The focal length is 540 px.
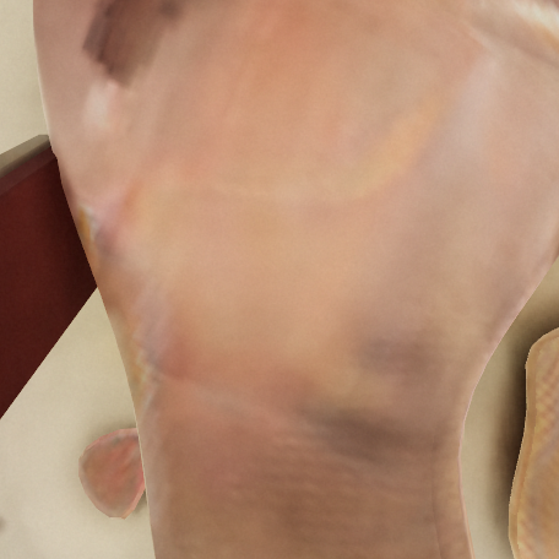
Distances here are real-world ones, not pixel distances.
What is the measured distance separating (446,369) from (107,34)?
0.052 m

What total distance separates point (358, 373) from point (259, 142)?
2.6cm

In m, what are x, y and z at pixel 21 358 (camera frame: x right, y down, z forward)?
(-0.027, 0.007, 0.066)

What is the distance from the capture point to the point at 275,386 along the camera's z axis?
0.202 feet

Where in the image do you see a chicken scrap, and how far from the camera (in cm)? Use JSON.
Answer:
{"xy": [118, 489], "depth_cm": 14.9}

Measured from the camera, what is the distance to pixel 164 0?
53mm

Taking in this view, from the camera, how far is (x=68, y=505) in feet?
0.513

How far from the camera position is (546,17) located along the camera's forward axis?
0.053 m

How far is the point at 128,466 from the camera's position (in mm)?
149

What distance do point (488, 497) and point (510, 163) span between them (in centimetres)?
11.7

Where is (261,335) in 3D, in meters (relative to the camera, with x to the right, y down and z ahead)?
(-0.001, 0.005, 0.061)

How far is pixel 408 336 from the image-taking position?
5.9 centimetres

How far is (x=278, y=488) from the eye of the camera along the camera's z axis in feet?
0.199

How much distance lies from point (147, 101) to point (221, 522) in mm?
44

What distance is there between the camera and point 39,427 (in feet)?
0.519
